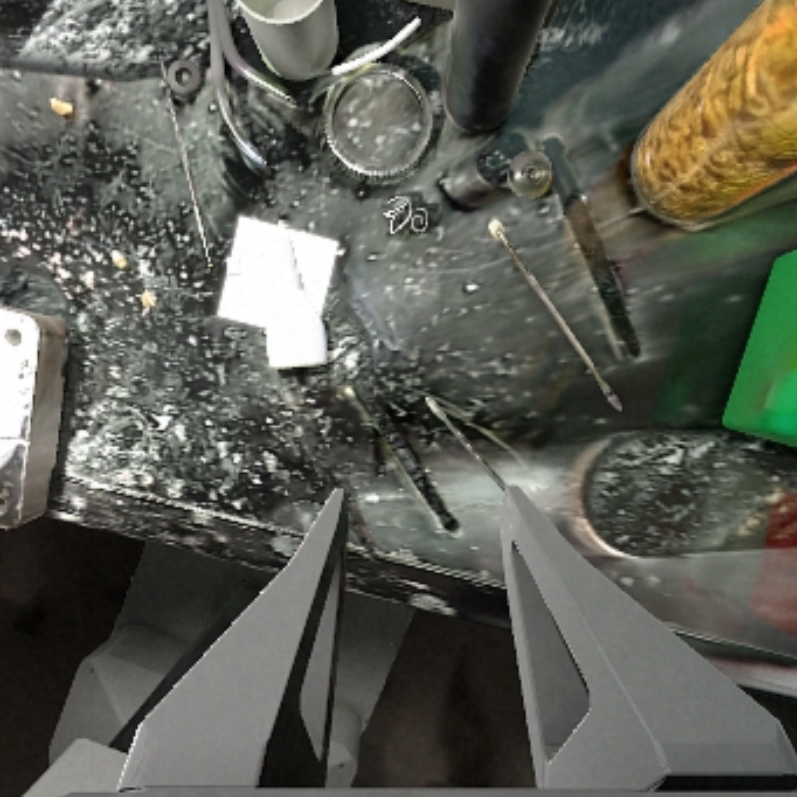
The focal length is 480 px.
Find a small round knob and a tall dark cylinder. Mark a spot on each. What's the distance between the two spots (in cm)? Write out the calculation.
Small round knob: pixel (527, 178), depth ≈ 32.8 cm
Tall dark cylinder: pixel (506, 31), depth ≈ 24.0 cm
Offset across the image ≈ 4.3 cm
Depth offset = 32.8 - 24.0 = 8.8 cm
Straight-line distance = √(offset across the image² + depth offset²) = √(4.3² + 8.8²) = 9.8 cm
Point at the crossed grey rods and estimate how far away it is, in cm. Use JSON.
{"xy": [225, 38], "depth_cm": 31.8}
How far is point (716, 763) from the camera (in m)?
0.061
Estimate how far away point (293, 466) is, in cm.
35.0
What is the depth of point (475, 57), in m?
0.262
